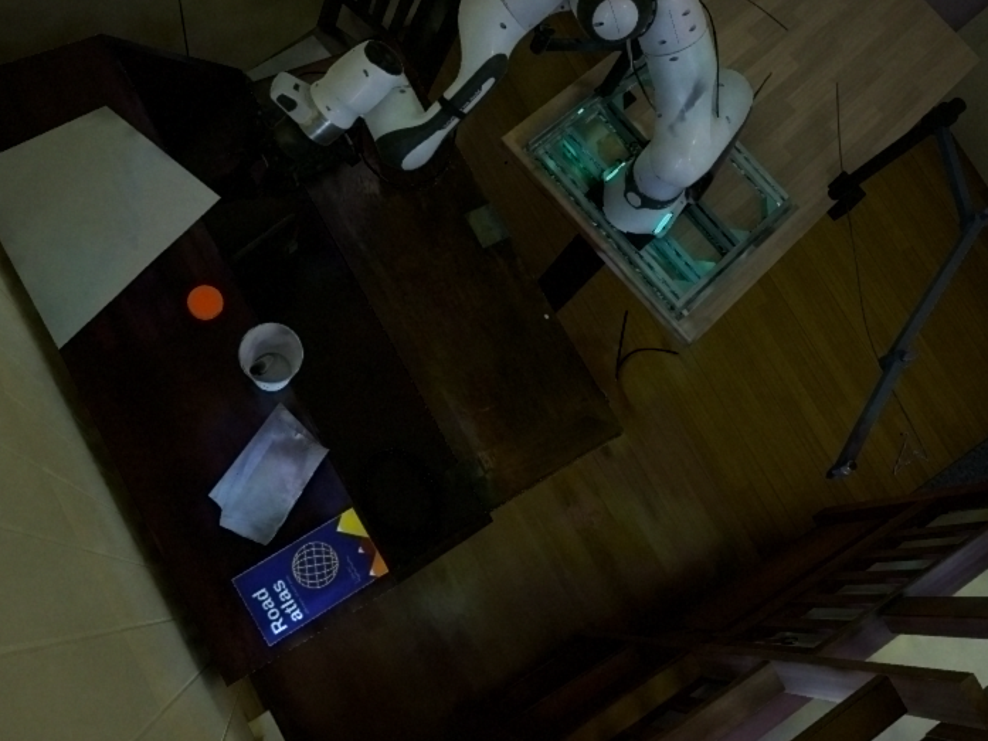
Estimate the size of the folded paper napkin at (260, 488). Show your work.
Real size ~ 18.0 cm
Endpoints: (230, 529), (307, 429)
Size in the image = sqrt((307 - 230)**2 + (529 - 429)**2) = 126 px
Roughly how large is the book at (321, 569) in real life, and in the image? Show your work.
Real size ~ 18.9 cm
Endpoints: (250, 612), (371, 540)
Size in the image = sqrt((371 - 250)**2 + (612 - 540)**2) = 141 px
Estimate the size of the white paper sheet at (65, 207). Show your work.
Real size ~ 27.6 cm
Endpoints: (10, 259), (143, 135)
Size in the image = sqrt((143 - 10)**2 + (259 - 135)**2) = 182 px
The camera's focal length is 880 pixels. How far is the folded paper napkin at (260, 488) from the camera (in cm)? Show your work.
Depth = focal length * real size / size in the image = 880 * 18.0 / 126 = 125.7 cm
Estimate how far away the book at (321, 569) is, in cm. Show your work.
Depth = focal length * real size / size in the image = 880 * 18.9 / 141 = 118.0 cm
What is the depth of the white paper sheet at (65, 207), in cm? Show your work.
Depth = focal length * real size / size in the image = 880 * 27.6 / 182 = 133.5 cm
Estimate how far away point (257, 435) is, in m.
1.311
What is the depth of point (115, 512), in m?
1.205
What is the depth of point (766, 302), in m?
2.853
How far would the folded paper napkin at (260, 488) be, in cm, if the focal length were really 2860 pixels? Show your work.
Depth = focal length * real size / size in the image = 2860 * 18.0 / 126 = 408.6 cm
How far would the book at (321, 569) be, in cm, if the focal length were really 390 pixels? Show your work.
Depth = focal length * real size / size in the image = 390 * 18.9 / 141 = 52.3 cm
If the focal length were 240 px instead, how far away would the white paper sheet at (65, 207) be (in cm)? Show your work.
Depth = focal length * real size / size in the image = 240 * 27.6 / 182 = 36.4 cm
